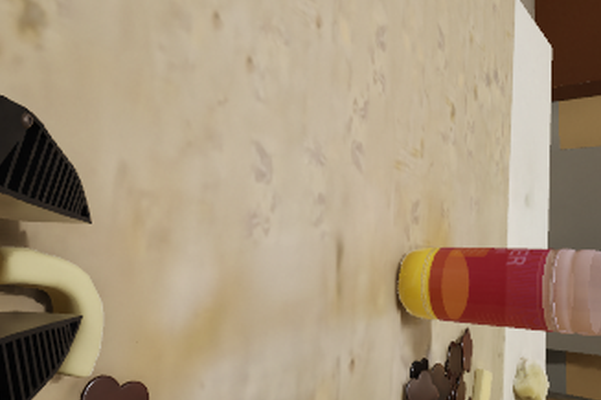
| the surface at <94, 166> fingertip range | 0.054 m |
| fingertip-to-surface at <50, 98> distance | 0.066 m |
